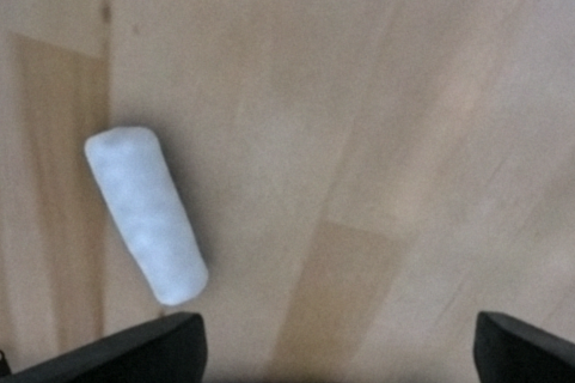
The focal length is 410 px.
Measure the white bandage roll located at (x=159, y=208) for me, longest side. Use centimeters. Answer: 7.6 cm.
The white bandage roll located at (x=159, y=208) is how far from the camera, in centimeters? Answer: 15.8 cm.
